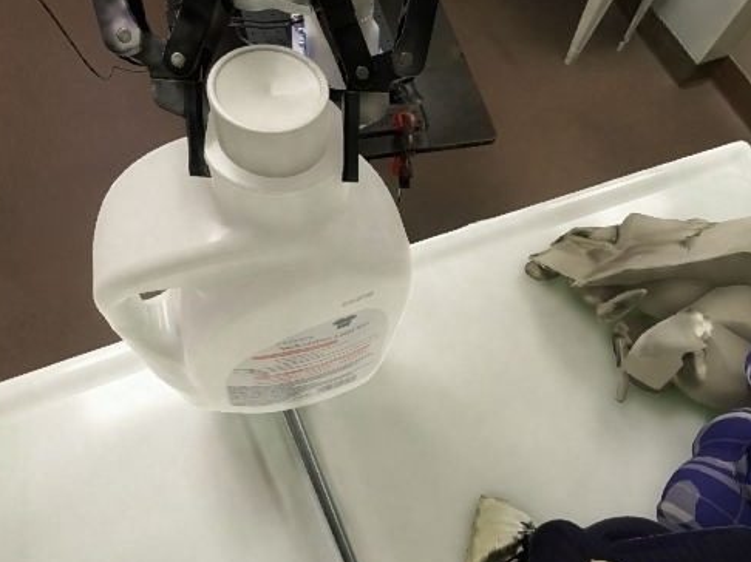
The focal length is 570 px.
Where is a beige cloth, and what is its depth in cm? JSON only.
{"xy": [708, 309], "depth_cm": 55.6}
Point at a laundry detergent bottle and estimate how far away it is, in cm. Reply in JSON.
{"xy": [286, 261], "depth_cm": 26.7}
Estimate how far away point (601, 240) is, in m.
0.628
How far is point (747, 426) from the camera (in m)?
0.485
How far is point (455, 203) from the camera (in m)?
2.033
